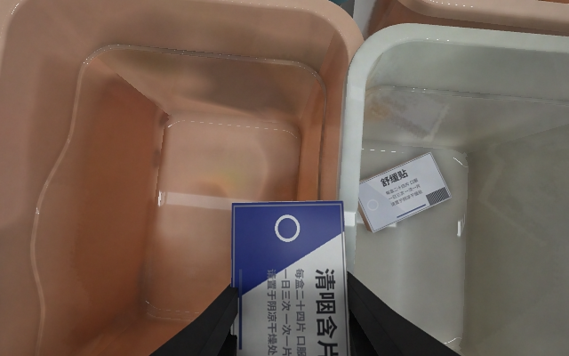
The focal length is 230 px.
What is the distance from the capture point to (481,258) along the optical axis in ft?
0.891

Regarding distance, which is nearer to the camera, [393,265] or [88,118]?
[88,118]

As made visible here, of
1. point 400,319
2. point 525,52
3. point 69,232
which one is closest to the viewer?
point 400,319

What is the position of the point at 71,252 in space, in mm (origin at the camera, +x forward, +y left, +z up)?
(189, 175, -61)

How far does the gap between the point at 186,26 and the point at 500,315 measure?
1.311ft

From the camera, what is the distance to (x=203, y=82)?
0.737 ft

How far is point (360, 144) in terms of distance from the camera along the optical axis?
132 millimetres

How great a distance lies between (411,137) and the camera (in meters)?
0.276

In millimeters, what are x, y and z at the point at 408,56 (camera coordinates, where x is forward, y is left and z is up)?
(150, -81, 79)

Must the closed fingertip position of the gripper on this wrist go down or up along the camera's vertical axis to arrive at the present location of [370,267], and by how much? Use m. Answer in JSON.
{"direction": "down", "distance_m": 0.066}

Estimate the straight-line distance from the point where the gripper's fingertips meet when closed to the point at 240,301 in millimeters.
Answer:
25

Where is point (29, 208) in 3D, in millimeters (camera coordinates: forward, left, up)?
(158, 175, -21)

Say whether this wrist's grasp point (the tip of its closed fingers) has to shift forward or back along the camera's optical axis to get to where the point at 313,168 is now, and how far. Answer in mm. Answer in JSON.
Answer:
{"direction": "forward", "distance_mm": 97}

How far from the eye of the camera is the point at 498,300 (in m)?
0.248

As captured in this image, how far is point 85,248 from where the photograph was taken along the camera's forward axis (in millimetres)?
202

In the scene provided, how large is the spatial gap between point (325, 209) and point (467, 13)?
0.157 metres

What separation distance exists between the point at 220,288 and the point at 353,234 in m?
0.227

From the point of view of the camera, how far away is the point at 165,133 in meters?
0.299

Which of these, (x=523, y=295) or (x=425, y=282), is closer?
(x=523, y=295)

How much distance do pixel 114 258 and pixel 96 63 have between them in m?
0.183

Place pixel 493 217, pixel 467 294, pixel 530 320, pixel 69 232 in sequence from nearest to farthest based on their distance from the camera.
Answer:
pixel 69 232, pixel 530 320, pixel 493 217, pixel 467 294

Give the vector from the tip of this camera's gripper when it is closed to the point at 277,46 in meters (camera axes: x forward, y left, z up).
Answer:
(0.069, 0.009, 0.147)

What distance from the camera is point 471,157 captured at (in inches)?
11.55

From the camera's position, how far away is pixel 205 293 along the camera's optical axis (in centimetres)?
28.9

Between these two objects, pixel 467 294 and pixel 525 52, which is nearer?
pixel 525 52

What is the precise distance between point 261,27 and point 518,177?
11.40 inches

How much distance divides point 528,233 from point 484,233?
4.6cm
